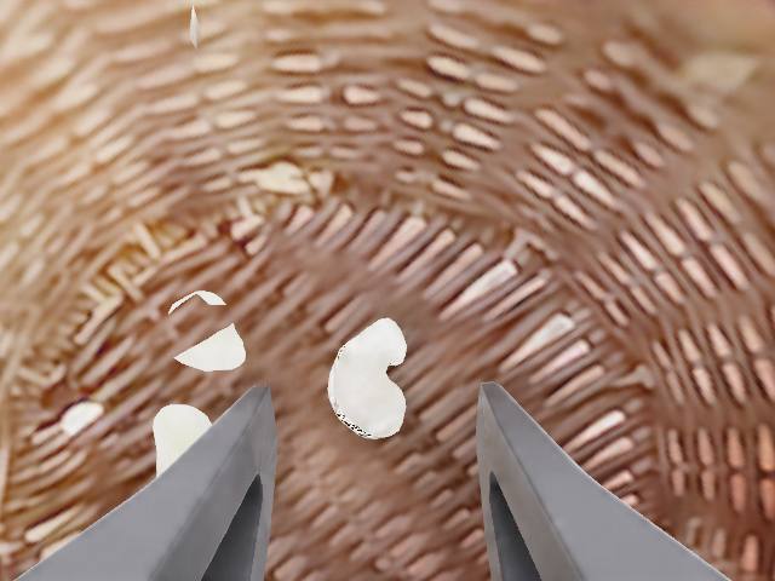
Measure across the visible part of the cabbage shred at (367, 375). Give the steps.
True size: about 2.4 cm
Opposite edges: (366, 438), (368, 326)
Size in pixels = sqrt((368 - 366)^2 + (438 - 326)^2) = 112 px
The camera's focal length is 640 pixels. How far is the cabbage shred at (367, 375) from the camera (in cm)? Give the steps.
Distance from the camera = focal length * true size / size in pixels = 640 * 2.4 / 112 = 13.7 cm
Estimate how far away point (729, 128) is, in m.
0.10
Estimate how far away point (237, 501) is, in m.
0.09
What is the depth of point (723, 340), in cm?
12.2
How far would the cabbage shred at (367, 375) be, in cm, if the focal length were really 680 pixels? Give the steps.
Distance from the camera = focal length * true size / size in pixels = 680 * 2.4 / 112 = 14.6 cm
